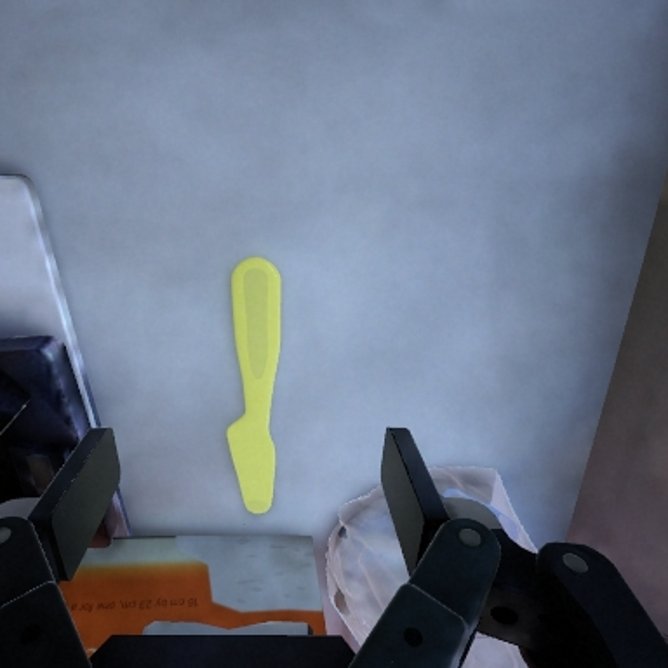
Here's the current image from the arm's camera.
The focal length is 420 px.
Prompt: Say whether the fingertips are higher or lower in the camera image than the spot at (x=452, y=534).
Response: higher

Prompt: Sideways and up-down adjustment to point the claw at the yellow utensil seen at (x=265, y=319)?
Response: 0.003 m right / 0.016 m up

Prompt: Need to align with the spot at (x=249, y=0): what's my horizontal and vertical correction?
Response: 0.001 m left / 0.138 m up

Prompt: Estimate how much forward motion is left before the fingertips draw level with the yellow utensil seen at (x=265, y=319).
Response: around 0.064 m

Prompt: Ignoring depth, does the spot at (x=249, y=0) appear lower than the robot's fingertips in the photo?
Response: no

